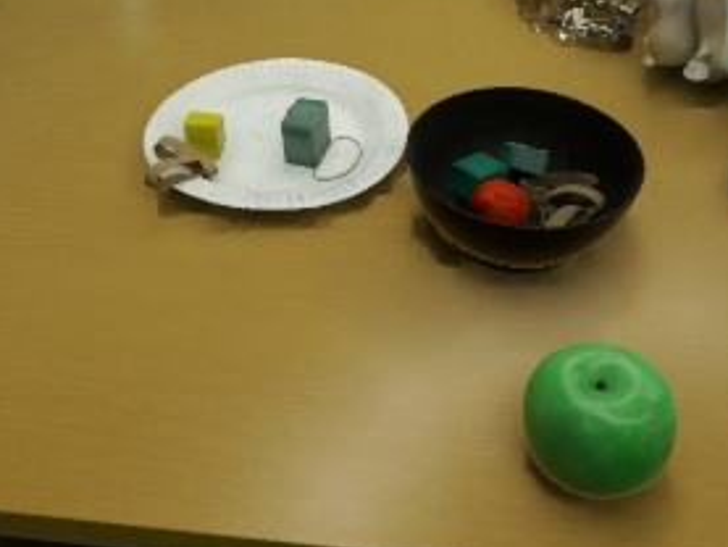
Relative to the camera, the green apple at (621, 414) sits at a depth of 361mm.
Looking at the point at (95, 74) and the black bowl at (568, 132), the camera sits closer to the black bowl at (568, 132).
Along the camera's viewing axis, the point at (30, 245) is 553mm out.
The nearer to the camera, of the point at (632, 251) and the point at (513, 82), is the point at (632, 251).
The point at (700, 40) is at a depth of 642mm.
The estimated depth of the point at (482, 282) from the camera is 519mm.
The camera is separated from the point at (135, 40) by 776mm.
